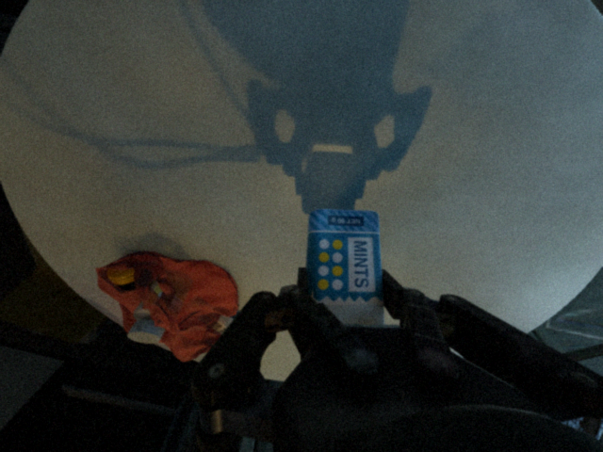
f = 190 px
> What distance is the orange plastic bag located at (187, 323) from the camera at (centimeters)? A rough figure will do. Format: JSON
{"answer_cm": 30}
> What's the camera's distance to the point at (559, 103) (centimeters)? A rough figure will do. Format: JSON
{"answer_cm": 16}
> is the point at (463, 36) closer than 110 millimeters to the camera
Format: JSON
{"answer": false}
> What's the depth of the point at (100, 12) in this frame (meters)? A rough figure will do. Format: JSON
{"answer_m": 0.15}
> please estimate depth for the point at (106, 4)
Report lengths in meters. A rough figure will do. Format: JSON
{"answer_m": 0.14}
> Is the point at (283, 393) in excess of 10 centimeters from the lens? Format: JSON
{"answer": false}
